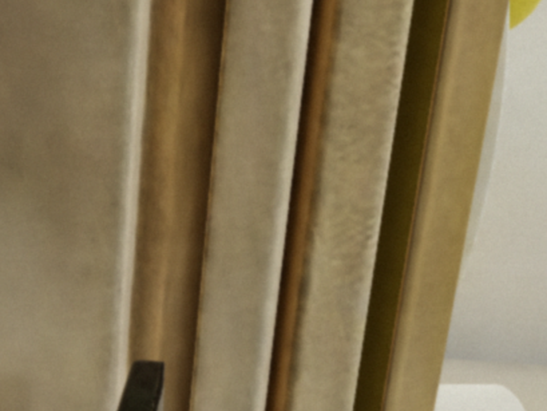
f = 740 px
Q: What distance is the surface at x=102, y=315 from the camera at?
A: From the viewpoint of this photo, the surface at x=102, y=315 is 7.9 inches away.
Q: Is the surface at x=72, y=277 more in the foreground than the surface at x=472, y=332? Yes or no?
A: Yes.
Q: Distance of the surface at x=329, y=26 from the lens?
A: As far as I can tell, the surface at x=329, y=26 is 7.8 inches from the camera.
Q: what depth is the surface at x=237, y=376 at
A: The distance between the lens and the surface at x=237, y=376 is 8.3 inches.
